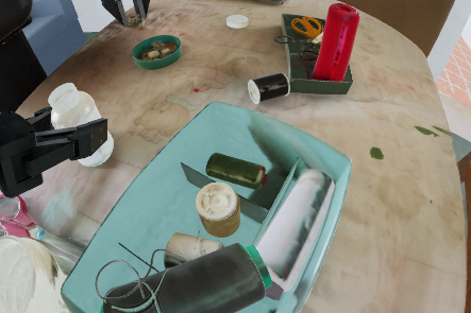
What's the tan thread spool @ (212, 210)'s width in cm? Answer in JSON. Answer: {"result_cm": 3.5}
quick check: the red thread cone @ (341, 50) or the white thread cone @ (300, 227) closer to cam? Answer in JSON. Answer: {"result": "white thread cone"}
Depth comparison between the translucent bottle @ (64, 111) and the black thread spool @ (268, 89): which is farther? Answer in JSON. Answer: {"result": "black thread spool"}
